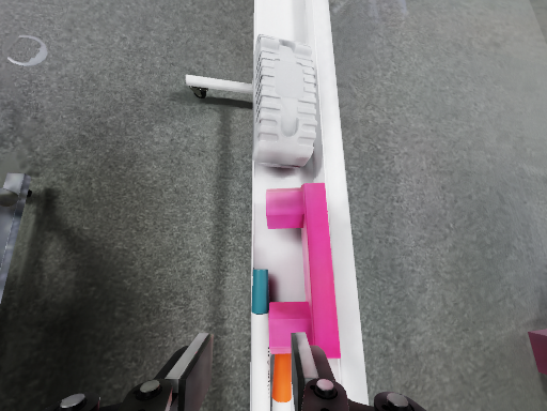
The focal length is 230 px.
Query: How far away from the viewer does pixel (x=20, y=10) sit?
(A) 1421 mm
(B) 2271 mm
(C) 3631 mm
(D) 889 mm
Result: D
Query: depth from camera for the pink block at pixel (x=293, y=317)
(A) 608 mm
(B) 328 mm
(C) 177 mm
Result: C
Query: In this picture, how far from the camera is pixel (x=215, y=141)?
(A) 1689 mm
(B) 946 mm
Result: B
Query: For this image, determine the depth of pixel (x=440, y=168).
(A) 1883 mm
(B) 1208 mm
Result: B
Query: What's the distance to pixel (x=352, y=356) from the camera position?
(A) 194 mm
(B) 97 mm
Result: A
